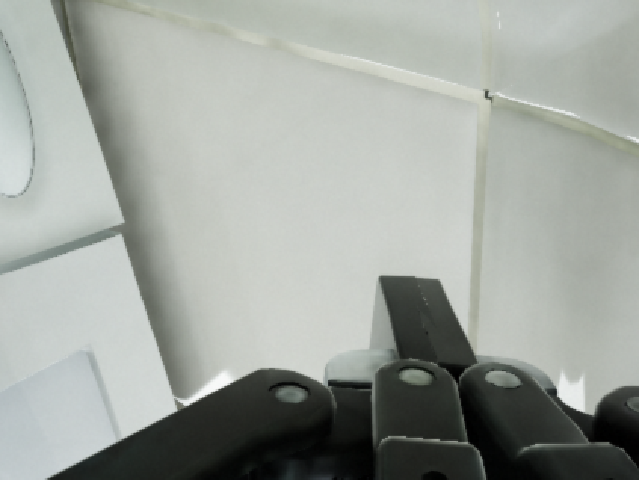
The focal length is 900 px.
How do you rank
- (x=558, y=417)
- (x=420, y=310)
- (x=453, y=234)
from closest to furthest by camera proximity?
(x=558, y=417) < (x=420, y=310) < (x=453, y=234)

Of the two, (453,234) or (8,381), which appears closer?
(453,234)

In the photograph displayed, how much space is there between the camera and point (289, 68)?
0.219 m

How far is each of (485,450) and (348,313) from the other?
0.410 feet

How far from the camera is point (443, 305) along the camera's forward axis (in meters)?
0.159

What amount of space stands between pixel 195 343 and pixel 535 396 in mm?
197

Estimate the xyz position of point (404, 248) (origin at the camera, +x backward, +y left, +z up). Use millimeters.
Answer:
(-218, -20, -2)

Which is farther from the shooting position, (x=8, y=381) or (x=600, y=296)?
(x=8, y=381)

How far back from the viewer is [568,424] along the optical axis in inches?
4.67

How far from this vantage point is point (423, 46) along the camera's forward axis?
0.188 m

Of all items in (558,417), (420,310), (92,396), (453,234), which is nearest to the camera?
(558,417)

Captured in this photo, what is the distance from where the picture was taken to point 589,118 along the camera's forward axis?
0.167 m

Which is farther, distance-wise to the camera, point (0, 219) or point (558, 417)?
point (0, 219)

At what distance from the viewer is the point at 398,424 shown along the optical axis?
0.116m

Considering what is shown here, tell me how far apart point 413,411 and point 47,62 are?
6.92 inches

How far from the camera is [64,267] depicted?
0.844ft

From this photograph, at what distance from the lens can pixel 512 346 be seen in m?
0.207

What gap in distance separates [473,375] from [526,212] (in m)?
0.068

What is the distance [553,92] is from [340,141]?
6.0cm

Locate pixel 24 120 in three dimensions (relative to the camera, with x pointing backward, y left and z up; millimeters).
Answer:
(-249, 82, 34)

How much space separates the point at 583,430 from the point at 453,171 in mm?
80

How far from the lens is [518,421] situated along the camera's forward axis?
118 millimetres

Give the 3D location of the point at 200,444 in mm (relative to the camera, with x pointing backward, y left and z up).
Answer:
(-108, 14, -24)
